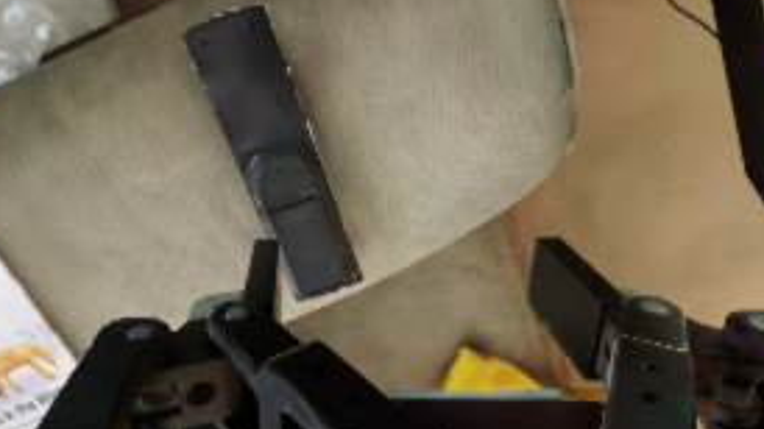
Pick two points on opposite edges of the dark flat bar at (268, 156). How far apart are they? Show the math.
Physical span ~ 4.7 cm
Edges: (239, 168), (311, 139)
Span in pixels = sqrt((311 - 239)**2 + (168 - 139)**2) = 78 px
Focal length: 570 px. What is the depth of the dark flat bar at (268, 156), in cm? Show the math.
Distance = focal length * physical span / span in pixels = 570 * 4.7 / 78 = 34.3 cm
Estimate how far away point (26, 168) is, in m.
0.36
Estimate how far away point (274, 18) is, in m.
0.35
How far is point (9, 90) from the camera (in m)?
0.39
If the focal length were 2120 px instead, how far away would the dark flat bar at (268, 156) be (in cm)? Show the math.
Distance = focal length * physical span / span in pixels = 2120 * 4.7 / 78 = 127.7 cm
